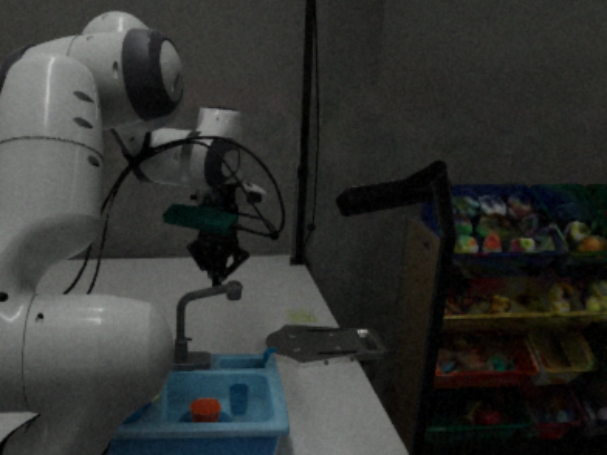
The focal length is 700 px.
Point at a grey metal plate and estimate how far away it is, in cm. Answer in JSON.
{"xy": [312, 353], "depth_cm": 162.7}
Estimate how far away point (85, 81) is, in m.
0.71
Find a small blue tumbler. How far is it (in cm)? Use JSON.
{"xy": [239, 409], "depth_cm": 134.7}
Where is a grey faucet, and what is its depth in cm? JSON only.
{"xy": [197, 358], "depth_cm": 140.7}
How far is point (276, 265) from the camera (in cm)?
218.7
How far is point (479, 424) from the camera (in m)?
2.19
